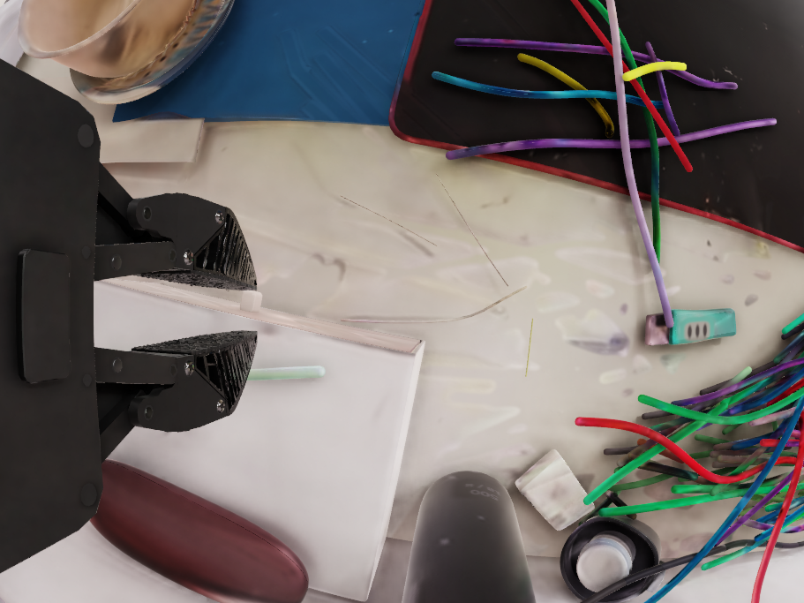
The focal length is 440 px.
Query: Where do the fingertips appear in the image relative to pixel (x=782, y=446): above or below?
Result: Above
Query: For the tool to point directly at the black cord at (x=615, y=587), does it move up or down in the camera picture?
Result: Down
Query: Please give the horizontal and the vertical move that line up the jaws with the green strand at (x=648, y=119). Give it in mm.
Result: Right: 242 millimeters, then up: 138 millimeters
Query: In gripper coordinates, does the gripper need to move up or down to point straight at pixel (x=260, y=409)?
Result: Down
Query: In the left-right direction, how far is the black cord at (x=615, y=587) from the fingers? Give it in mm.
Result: Right: 197 millimeters
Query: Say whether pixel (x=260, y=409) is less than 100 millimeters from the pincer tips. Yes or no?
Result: Yes
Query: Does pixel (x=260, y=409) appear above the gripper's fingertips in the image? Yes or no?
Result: No
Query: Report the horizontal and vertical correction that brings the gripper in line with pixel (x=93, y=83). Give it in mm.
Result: Left: 212 millimeters, then up: 192 millimeters
